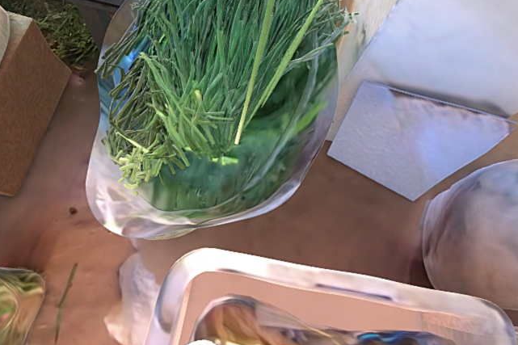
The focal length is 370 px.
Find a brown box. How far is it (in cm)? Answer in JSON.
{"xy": [39, 82], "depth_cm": 89.6}
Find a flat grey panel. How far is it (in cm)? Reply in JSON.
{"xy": [417, 127], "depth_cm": 89.4}
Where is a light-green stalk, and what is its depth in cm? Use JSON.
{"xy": [291, 48], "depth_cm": 59.3}
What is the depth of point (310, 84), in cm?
69.0
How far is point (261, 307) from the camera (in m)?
0.51
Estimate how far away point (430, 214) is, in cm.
108.0
